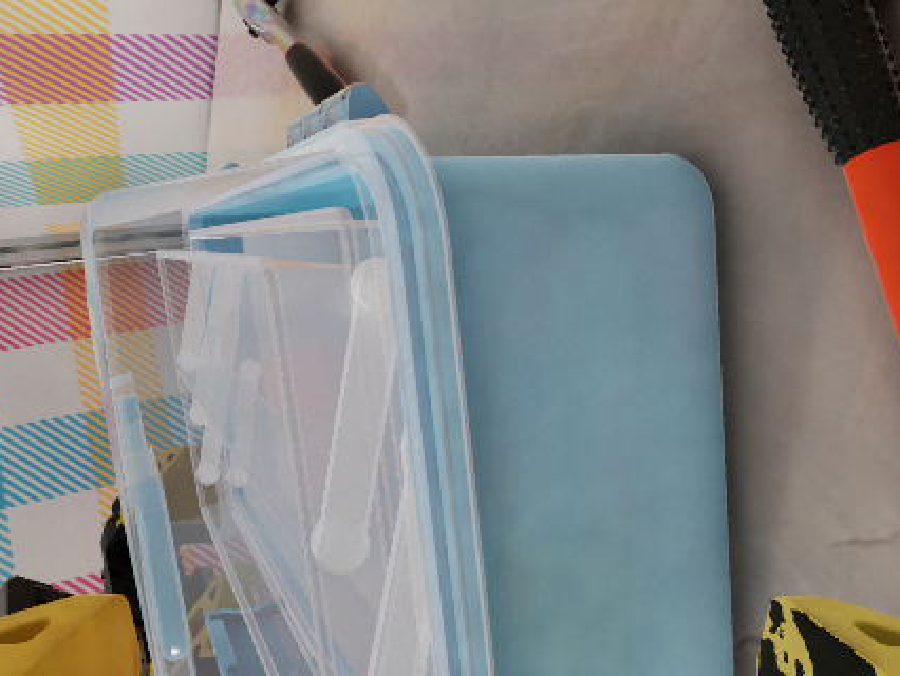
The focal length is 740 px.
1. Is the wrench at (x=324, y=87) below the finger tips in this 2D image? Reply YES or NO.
NO
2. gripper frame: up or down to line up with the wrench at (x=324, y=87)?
up
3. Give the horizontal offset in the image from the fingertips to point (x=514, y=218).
right 1.2 cm
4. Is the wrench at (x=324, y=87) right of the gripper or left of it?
left
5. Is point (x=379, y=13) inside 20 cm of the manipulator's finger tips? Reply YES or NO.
NO
